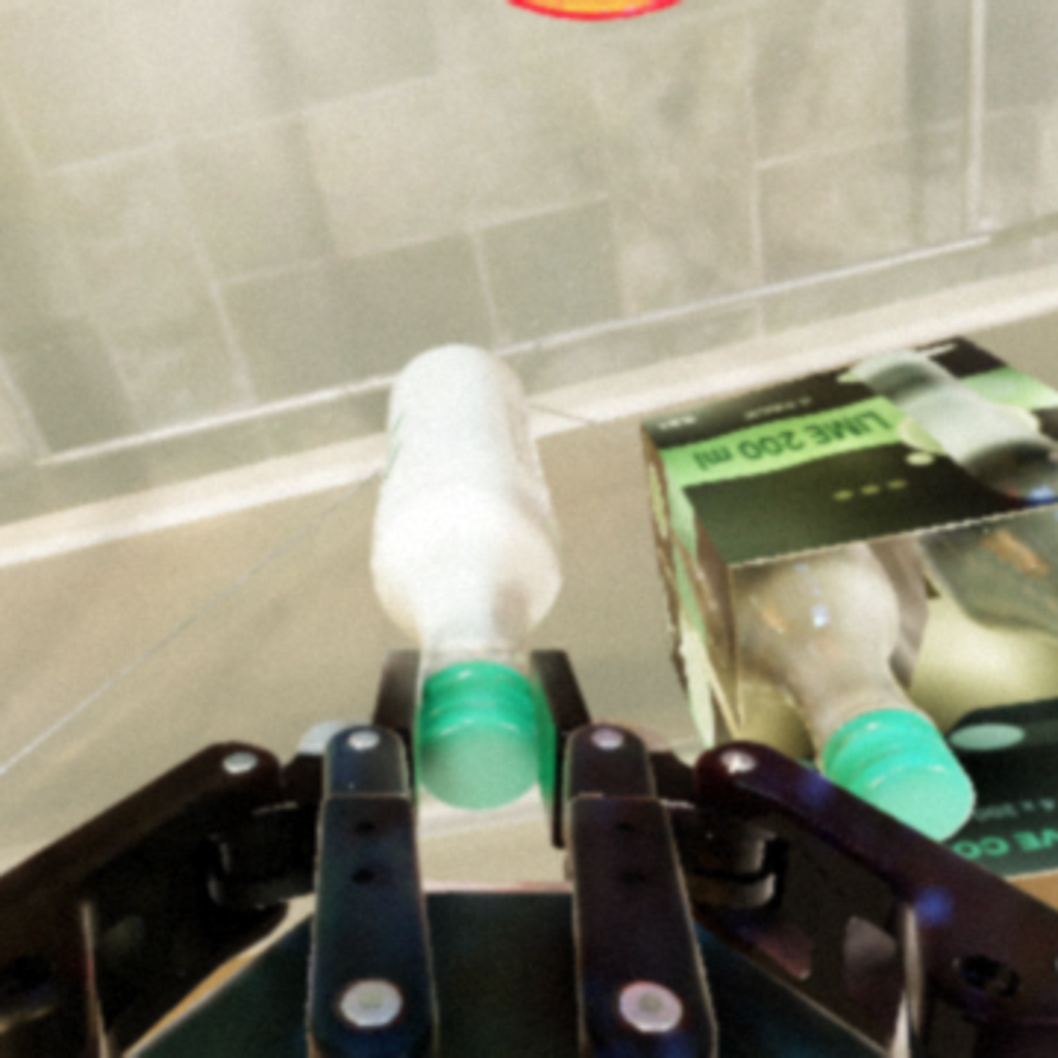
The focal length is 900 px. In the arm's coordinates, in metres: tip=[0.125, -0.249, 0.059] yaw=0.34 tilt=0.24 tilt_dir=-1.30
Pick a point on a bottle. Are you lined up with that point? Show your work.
Bottle: pixel (471, 442)
Going straight down, the gripper lands at: (471, 422)
Error right in the image ≈ 0.000 m
Error up in the image ≈ 0.026 m (measured parallel to the ground, though from here the point appears below the landing spot)
Image right, in the arm's axes = (cos(yaw), sin(yaw)) = (cos(0.34), sin(0.34)) = (0.943, 0.333)
Image up, in the arm's axes = (-sin(yaw), cos(yaw)) = (-0.333, 0.943)
Move = error right × image right + error up × image up = 0.000 × (0.943, 0.333) + 0.026 × (-0.333, 0.943) = (-0.009, 0.025) m
New position = tip + move = (0.125, -0.249) + (-0.009, 0.025) = (0.116, -0.224) m
Length of the move = √((-0.009)² + 0.025²) = 0.027 m
Lined up (within 0.02 m)? 0.027 ≥ 0.02, so no
